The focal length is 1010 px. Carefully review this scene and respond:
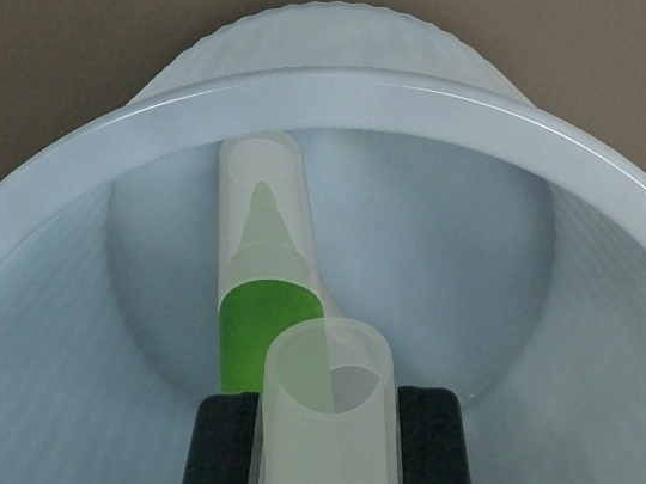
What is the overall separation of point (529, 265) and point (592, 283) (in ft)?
0.093

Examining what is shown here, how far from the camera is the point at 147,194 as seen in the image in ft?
0.585

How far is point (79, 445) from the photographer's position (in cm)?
14.7

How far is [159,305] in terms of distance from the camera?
0.184 metres

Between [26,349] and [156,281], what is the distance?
0.165 feet

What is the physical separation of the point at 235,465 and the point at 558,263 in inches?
3.83

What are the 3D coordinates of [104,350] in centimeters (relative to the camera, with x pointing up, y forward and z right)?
(-1.8, 16.8, -3.6)

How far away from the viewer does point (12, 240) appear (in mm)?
88

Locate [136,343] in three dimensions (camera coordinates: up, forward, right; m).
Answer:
(-0.018, 0.183, -0.034)

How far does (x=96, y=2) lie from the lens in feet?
0.573

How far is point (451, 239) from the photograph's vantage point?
0.182 meters

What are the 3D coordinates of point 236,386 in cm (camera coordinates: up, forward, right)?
(-1.9, 13.4, -1.2)

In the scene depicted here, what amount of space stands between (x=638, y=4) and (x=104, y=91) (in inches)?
3.72

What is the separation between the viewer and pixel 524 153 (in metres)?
0.085

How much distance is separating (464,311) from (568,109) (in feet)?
0.135

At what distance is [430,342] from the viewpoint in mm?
186

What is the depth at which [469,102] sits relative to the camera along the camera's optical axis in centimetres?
8.4

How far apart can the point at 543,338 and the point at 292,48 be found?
0.081 meters
